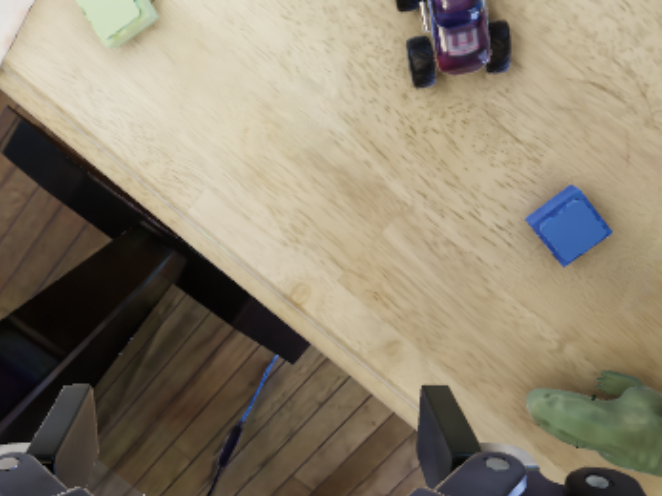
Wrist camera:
(1) Move the jaws to point at the green dinosaur toy at <619, 430>: how far each way?
A) 19.7 centimetres to the right, then 11.1 centimetres down B) 19.7 centimetres to the left, then 11.1 centimetres down C) 19.7 centimetres to the left, then 11.1 centimetres up D) 19.7 centimetres to the right, then 11.1 centimetres up
Solution: A
(2) In which direction and by how much should the end effector translate sideways to align with the purple monster truck toy at <472, 37>?
A) 10.3 centimetres to the right B) 10.3 centimetres to the left
Solution: A
(3) To aim at the surface at <634, 84>, where should the TCP go, across and up or down?
A) 20.1 centimetres to the left, then 7.0 centimetres down B) 20.1 centimetres to the right, then 7.0 centimetres up C) 20.1 centimetres to the left, then 7.0 centimetres up D) 20.1 centimetres to the right, then 7.0 centimetres down
Solution: B
(4) In the end effector's frame, what displacement reaches the surface at <386, 115>?
A) 6.9 centimetres to the right, then 5.2 centimetres up, then 25.2 centimetres forward B) 6.9 centimetres to the left, then 5.2 centimetres down, then 25.2 centimetres forward C) 6.9 centimetres to the left, then 5.2 centimetres up, then 25.2 centimetres forward D) 6.9 centimetres to the right, then 5.2 centimetres down, then 25.2 centimetres forward
Solution: A
(5) The blue toy brick at <571, 239>: left or right of the hand?
A) left B) right
Solution: B
(6) Give the two-axis move, ignoring depth, that centers the gripper on the surface at <651, 420>.
A) 21.3 centimetres to the right, then 10.4 centimetres up B) 21.3 centimetres to the right, then 10.4 centimetres down C) 21.3 centimetres to the left, then 10.4 centimetres up D) 21.3 centimetres to the left, then 10.4 centimetres down
Solution: B
